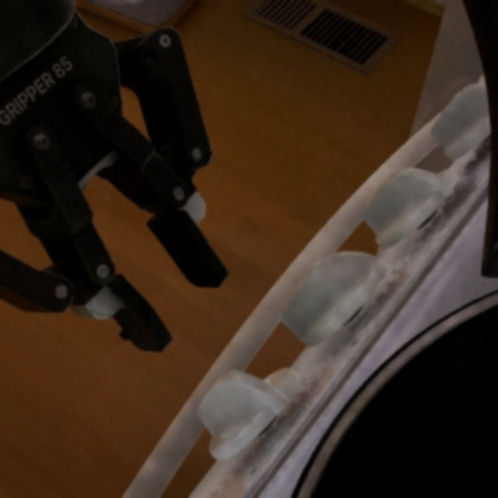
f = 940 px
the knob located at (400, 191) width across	1.2 in
